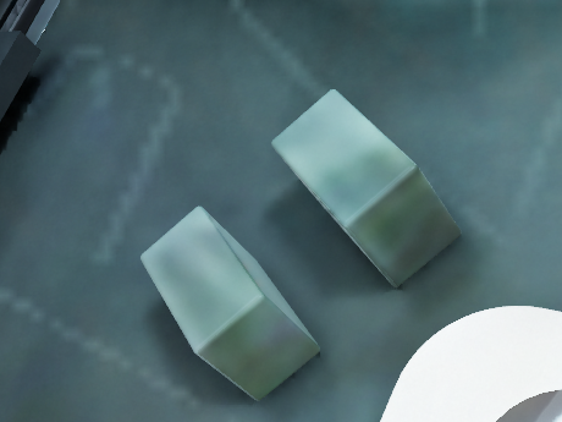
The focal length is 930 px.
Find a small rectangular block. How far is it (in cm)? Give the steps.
Location: (189, 280)
Edge pixels: (165, 233), (285, 380)
Size in the image = sqrt((285 - 165)^2 + (380 - 233)^2) = 190 px
Real size: about 4.6 cm
Distance from the camera = focal length * real size / size in the image = 930 * 4.6 / 190 = 22.5 cm
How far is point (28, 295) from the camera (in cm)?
29.4
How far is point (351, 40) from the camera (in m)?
0.270
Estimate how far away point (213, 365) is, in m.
0.208
